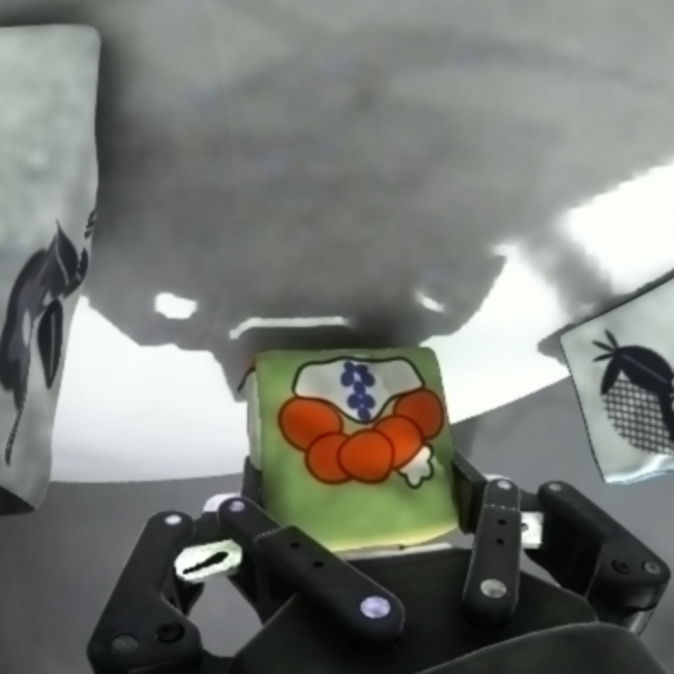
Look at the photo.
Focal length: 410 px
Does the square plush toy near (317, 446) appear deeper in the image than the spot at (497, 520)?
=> Yes.
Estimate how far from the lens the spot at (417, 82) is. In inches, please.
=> 3 inches.
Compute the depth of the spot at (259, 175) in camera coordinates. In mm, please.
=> 101 millimeters.
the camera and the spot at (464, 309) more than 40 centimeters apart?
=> No.
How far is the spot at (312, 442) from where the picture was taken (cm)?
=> 14 centimeters.
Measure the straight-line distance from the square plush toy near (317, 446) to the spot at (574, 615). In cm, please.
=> 10 centimeters.
